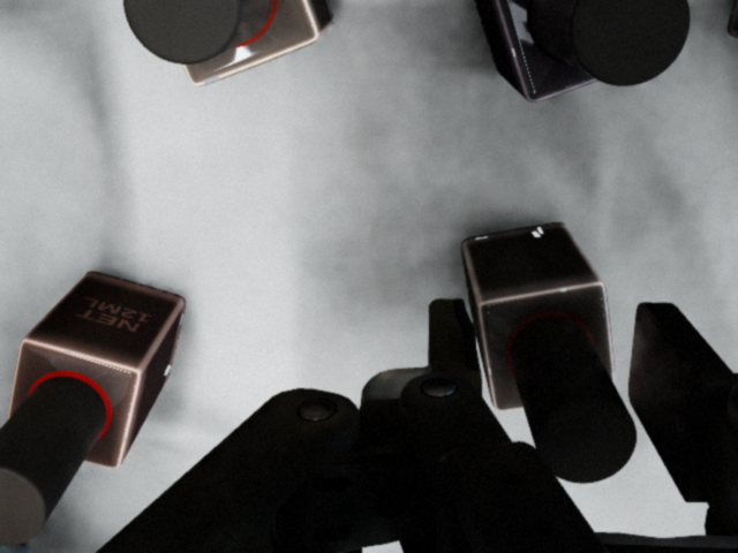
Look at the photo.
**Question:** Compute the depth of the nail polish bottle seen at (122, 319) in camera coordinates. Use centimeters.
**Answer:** 19.8

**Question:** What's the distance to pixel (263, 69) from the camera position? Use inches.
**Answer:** 8.0

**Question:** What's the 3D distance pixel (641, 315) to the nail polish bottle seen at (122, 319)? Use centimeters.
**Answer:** 11.6

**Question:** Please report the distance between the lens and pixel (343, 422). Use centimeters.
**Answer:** 11.5

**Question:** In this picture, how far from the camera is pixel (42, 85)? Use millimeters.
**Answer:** 206

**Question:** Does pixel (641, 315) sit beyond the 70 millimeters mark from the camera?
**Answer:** Yes.

